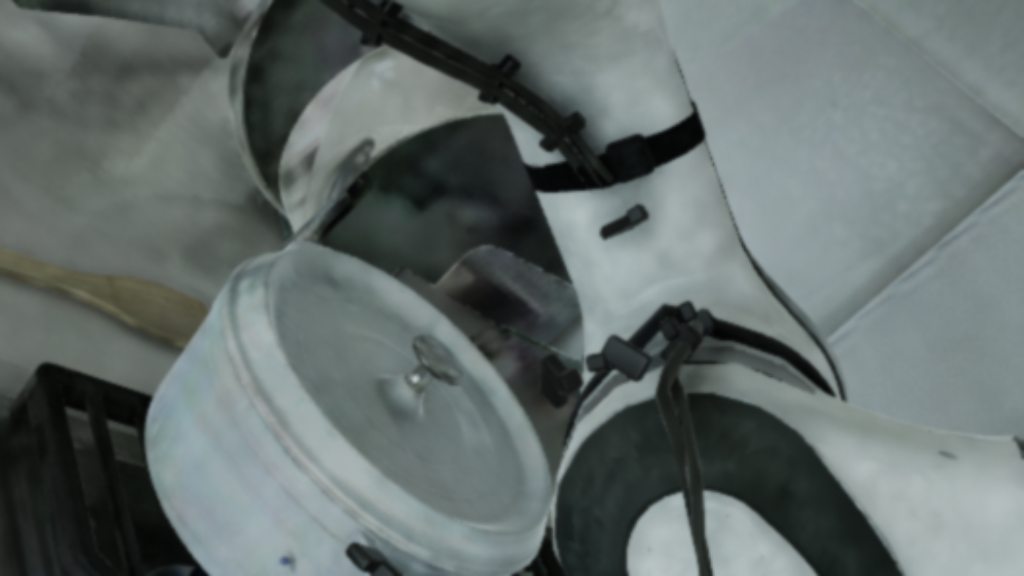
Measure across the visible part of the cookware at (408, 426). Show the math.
Physical span ≈ 23.5 cm
Edges: (244, 262), (536, 554)
Apparent span = √((536 - 244)² + (554 - 262)²) = 413 px
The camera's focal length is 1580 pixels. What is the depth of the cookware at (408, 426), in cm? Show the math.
Depth = focal length × physical span / apparent span = 1580 × 23.5 / 413 = 89.9 cm
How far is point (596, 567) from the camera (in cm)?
47.4
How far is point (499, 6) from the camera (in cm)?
48.1
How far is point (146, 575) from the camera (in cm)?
95.6
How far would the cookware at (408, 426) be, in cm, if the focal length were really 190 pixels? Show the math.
Depth = focal length × physical span / apparent span = 190 × 23.5 / 413 = 10.8 cm
